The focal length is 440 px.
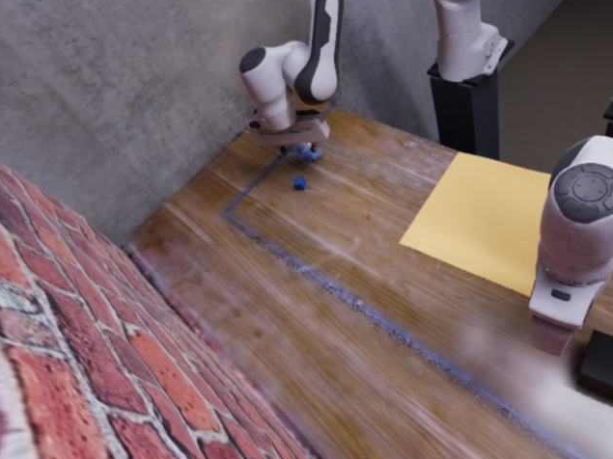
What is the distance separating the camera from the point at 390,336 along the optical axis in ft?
2.923

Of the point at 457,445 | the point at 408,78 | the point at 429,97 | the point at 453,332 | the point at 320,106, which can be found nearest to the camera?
the point at 457,445

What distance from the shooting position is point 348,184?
1.165m

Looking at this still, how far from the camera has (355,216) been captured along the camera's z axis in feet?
3.592

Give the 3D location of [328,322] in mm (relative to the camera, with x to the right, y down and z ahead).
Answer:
(49, 200, 957)

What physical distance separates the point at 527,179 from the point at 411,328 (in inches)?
17.28

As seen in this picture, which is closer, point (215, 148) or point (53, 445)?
point (53, 445)

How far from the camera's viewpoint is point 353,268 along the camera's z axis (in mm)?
1011

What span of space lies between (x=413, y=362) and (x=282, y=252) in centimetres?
42.4

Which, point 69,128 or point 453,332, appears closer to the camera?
point 453,332

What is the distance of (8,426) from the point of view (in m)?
0.273

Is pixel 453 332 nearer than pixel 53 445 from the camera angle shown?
No

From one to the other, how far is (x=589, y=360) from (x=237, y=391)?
1.901 ft

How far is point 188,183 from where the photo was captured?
1.401 m

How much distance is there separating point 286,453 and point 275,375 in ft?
0.904

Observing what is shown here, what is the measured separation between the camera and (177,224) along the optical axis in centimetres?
130.9

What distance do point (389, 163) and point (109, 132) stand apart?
75.3 cm

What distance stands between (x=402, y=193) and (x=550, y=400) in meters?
0.544

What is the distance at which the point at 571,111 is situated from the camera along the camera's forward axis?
2.114 metres

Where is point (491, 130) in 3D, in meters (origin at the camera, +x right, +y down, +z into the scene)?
(0.618, -0.330, 1.430)

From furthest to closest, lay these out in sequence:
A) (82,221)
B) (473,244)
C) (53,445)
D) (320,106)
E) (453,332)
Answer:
(320,106) → (82,221) → (473,244) → (453,332) → (53,445)

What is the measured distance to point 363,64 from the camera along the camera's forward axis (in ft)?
5.610

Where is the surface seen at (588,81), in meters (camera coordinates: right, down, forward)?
(1.458, -0.766, 2.184)
